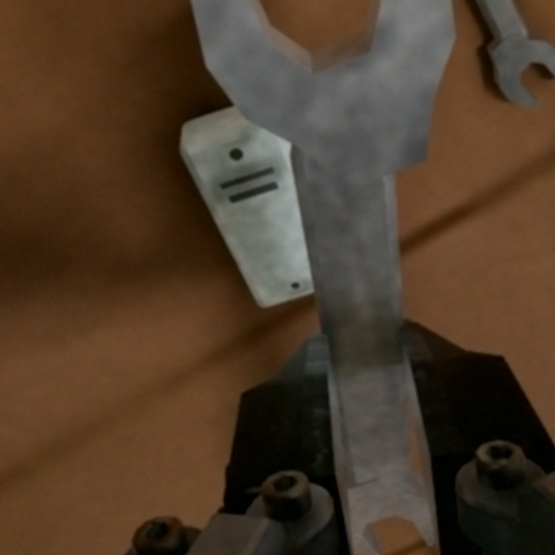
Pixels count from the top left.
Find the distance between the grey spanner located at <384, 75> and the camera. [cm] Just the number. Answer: 9.3
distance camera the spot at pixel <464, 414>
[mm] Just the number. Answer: 89
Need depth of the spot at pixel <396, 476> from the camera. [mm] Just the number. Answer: 167
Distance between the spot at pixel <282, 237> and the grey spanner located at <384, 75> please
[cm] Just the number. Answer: 6.7
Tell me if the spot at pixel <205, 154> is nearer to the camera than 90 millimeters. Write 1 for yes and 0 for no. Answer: 0
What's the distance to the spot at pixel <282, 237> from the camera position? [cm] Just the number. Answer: 15.5
